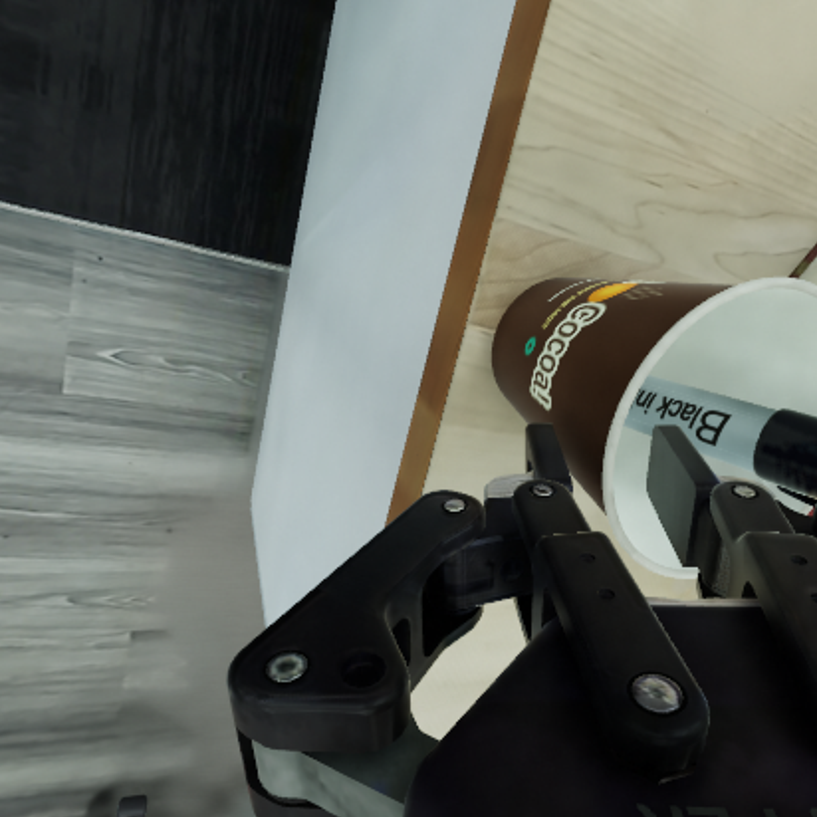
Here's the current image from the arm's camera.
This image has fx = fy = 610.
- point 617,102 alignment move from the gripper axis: 19 millimeters right / 98 millimeters up
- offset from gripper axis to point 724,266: 79 millimeters right / 33 millimeters up
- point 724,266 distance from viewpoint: 281 millimeters
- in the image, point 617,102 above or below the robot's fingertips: above
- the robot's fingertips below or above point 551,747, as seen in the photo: above
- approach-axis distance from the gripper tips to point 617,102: 109 millimeters
